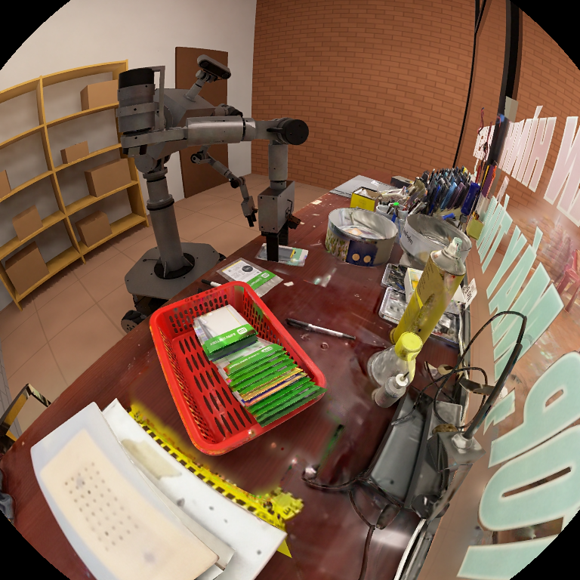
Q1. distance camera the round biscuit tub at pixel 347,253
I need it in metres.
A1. 0.651 m.

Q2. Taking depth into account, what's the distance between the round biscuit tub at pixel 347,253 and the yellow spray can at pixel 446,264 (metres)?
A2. 0.342 m.

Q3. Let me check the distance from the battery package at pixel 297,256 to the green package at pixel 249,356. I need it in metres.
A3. 0.378 m.

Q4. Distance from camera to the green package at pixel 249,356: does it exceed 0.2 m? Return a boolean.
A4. True

